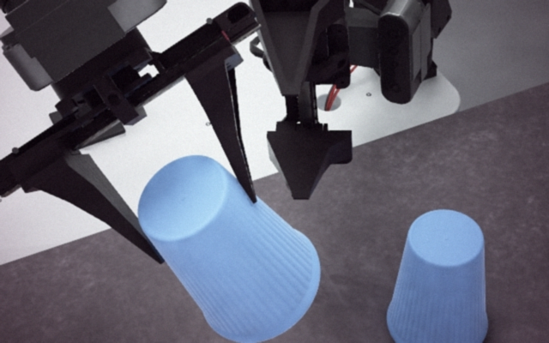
(1) What is the true 3D distance from pixel (201, 335) to the blue cup seen at (440, 303)?
[a] 19.6 centimeters
[b] 10.9 centimeters
Solution: a
(2) Is it the case that pixel (480, 4) lies farther from the camera than pixel (81, 261)?
[a] Yes
[b] No
Solution: a
(3) Depth to the blue cup seen at (440, 303), please.
[a] 75.5 centimeters
[b] 52.6 centimeters
[c] 36.7 centimeters
Solution: a
(4) For this image, determine the depth of pixel (467, 295).
[a] 169.0 centimeters
[b] 253.1 centimeters
[c] 112.9 centimeters
[d] 75.4 centimeters
Solution: d
(5) Distance between pixel (286, 210) and pixel (436, 16) please
[a] 22.8 centimeters
[b] 106.6 centimeters
[c] 10.5 centimeters
[d] 49.3 centimeters
Solution: a
